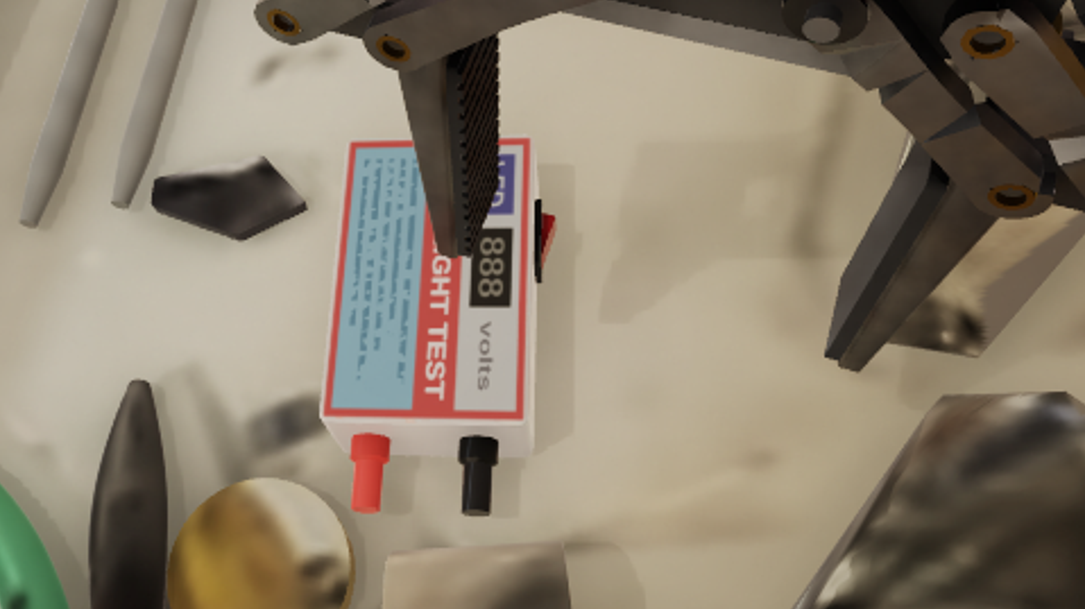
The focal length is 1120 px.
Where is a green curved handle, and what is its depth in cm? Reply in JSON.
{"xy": [28, 596], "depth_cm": 30.6}
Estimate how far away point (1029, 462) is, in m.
0.263
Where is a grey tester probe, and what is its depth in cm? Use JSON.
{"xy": [82, 75], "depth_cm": 38.9}
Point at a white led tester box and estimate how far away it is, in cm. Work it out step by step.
Pixel: (404, 309)
Edges: (329, 312), (536, 333)
Apparent size = √((536 − 329)² + (333 − 312)²) = 208 px
True size ≈ 5.8 cm
Depth = focal length × true size / apparent size = 1120 × 5.8 / 208 = 31.2 cm
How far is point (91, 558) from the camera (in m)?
0.314
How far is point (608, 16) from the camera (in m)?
0.164
